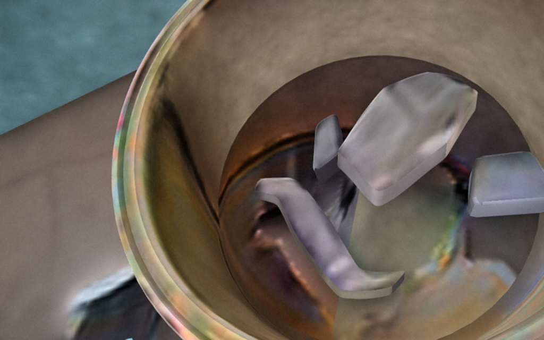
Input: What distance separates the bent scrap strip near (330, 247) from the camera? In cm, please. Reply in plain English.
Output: The bent scrap strip near (330, 247) is at a depth of 16.1 centimetres.
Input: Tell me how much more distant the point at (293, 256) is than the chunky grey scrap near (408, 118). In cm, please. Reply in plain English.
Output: Relative to the camera, the point at (293, 256) is deeper than the chunky grey scrap near (408, 118) by 2.5 centimetres.
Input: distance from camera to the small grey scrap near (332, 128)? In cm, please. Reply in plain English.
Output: In this image, the depth of the small grey scrap near (332, 128) is roughly 17.1 centimetres.
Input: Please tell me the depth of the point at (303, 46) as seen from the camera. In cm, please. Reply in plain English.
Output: The distance from the camera to the point at (303, 46) comes out to 20.8 centimetres.
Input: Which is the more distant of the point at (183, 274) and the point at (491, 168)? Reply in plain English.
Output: Between the point at (183, 274) and the point at (491, 168), the object deeper in the scene is the point at (491, 168).
